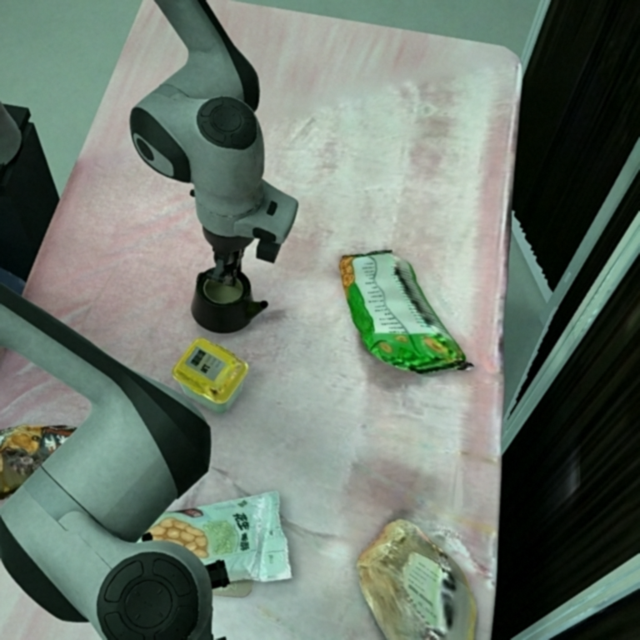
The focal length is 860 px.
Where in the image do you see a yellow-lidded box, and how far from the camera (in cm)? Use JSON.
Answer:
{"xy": [214, 363], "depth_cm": 118.0}

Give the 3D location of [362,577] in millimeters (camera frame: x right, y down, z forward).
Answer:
(56, 334, 1112)

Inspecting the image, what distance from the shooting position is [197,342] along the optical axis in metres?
1.195

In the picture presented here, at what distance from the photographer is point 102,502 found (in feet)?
2.071

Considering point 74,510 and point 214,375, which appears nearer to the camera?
point 74,510

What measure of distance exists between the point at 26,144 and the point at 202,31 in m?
0.562

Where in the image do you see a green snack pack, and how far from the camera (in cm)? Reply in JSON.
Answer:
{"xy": [411, 345], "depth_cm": 126.5}

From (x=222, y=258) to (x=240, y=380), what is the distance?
6.65 inches

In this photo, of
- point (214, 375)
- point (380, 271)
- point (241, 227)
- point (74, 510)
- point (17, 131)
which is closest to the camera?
point (74, 510)

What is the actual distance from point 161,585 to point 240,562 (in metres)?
0.516

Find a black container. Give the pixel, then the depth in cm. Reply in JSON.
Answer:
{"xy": [213, 315], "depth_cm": 124.0}

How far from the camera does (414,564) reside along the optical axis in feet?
3.611

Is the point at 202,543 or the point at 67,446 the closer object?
the point at 67,446

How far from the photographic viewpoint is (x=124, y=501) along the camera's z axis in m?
0.638

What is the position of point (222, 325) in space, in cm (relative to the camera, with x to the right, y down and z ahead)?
(-14.3, 0.8, 125.2)

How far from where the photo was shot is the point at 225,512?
111.2cm

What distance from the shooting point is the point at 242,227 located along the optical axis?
42.96 inches

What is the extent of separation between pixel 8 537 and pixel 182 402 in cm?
15.9

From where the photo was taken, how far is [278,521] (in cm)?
112.9

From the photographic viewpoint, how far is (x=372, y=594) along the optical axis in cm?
109.9
